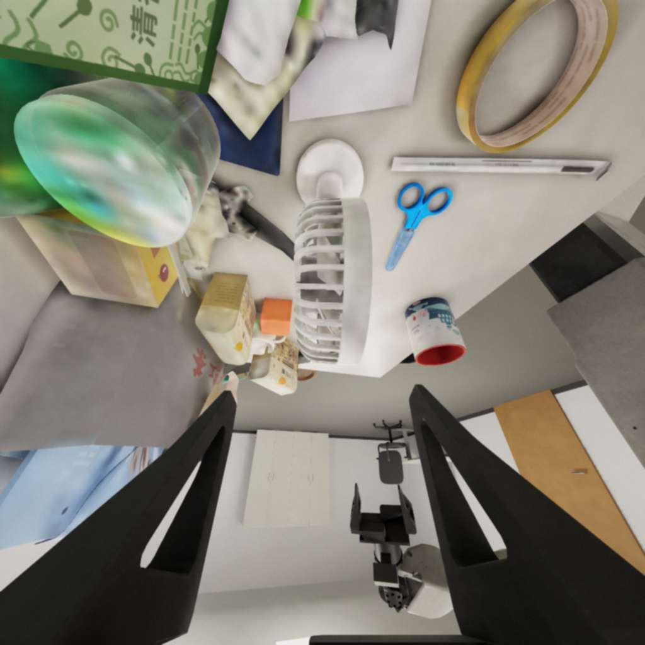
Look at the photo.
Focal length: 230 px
Left or right: where is the cream box seen at (222, 311) relative to the jaws? -> Left.
Relative to the hand, does the spot at pixel (226, 325) fall on the left or right? -> Left.
The yellow tape roll seen at (606, 12) or the translucent jar — which is the hand nearer to? -> The translucent jar.
Looking at the image, is the white paper wrapped straw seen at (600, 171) situated on the gripper's left or right? -> Right.
